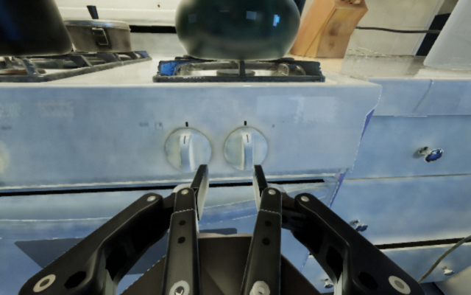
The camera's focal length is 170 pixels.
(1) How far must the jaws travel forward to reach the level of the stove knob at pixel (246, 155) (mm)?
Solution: 46 mm
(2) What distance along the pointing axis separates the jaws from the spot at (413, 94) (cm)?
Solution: 13.6 cm
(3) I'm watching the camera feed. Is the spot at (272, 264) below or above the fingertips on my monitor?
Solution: below
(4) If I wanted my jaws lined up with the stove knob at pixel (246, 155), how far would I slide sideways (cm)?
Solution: right 1.8 cm
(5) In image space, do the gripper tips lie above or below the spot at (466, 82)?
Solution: below
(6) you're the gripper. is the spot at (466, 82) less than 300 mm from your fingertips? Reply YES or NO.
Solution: NO
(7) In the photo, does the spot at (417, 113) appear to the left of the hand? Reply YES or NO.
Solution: NO
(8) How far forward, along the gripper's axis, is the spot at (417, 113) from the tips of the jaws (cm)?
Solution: 14.4 cm
